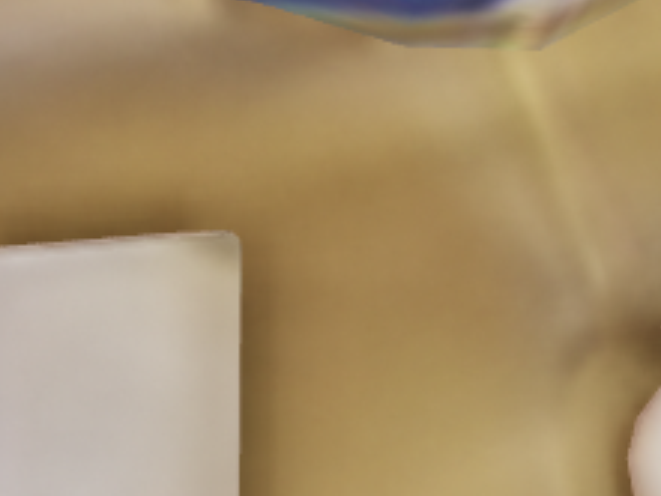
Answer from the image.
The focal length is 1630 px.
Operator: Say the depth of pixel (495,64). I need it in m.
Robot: Approximately 0.156 metres
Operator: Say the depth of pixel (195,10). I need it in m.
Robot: Approximately 0.155 metres
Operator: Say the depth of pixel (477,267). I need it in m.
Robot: Approximately 0.152 metres
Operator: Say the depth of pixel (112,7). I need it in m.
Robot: Approximately 0.154 metres
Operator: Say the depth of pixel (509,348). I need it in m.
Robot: Approximately 0.150 metres
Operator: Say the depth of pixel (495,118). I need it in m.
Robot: Approximately 0.155 metres
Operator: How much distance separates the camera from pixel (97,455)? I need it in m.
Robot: Approximately 0.136 metres
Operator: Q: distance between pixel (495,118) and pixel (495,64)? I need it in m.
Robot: Approximately 0.005 metres
